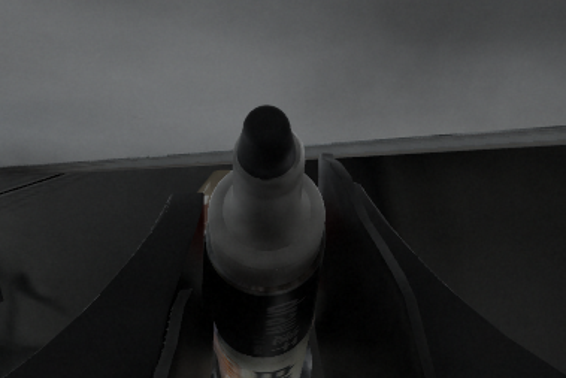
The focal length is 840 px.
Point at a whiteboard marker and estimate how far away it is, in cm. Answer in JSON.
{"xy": [277, 194], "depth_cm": 8.3}
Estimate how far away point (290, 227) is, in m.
0.091
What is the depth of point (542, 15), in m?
0.201
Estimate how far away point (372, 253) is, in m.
0.087
